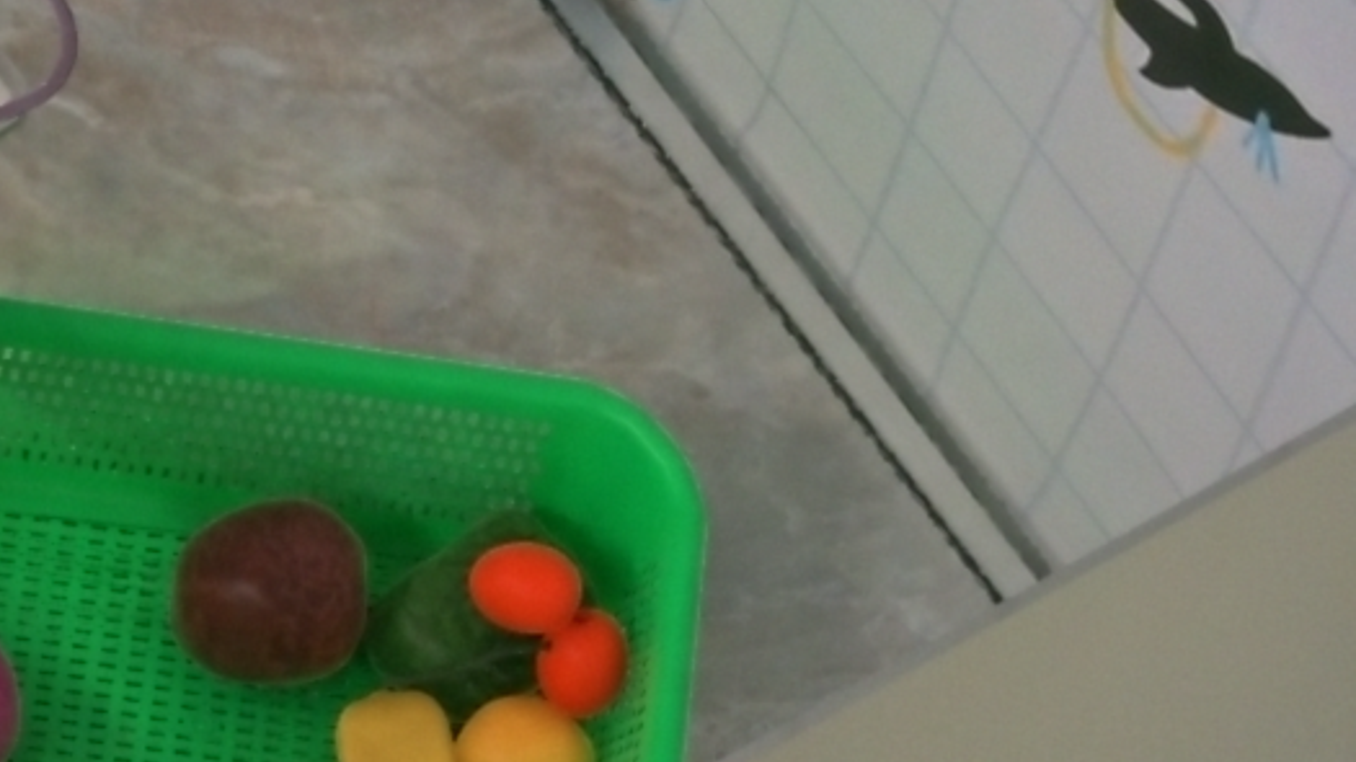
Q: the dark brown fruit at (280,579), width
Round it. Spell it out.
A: Eight centimetres
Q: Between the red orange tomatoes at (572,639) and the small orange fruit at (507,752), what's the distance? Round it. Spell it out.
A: Five centimetres
